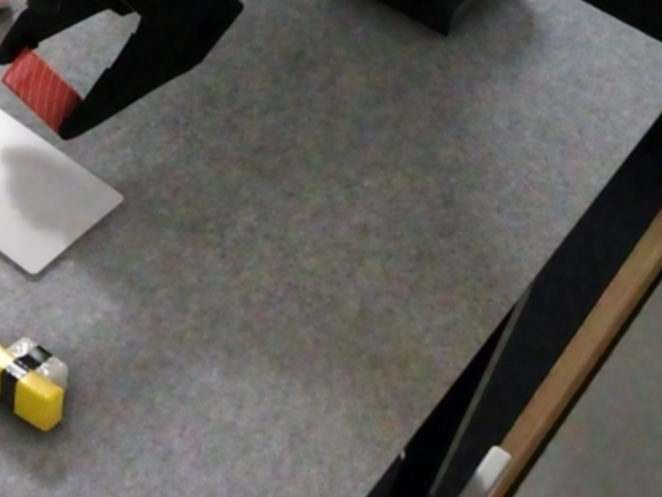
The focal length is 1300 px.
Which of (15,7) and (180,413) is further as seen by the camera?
(15,7)

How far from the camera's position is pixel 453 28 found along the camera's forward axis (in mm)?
709

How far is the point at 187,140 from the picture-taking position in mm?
637

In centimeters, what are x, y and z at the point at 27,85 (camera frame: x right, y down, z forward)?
(-13.9, -7.5, 58.5)

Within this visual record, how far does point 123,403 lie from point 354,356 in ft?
0.344

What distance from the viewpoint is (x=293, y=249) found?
23.84 inches

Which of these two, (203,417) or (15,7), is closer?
(203,417)

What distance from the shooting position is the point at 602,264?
5.120 ft

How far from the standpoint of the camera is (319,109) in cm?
66.1

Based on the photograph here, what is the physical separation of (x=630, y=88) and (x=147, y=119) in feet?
0.839

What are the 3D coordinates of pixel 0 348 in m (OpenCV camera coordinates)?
(-0.137, 0.041, 0.526)

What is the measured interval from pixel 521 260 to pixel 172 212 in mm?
166

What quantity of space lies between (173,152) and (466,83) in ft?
0.532

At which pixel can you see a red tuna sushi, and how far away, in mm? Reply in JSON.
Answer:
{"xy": [27, 85], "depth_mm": 585}

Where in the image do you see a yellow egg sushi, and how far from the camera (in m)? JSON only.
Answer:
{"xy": [39, 397], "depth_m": 0.513}

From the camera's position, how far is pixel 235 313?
0.579m

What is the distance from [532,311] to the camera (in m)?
1.504

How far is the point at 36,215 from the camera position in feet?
1.943

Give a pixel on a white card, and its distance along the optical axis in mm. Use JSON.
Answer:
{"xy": [39, 188], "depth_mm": 602}

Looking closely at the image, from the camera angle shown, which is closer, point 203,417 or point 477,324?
point 203,417
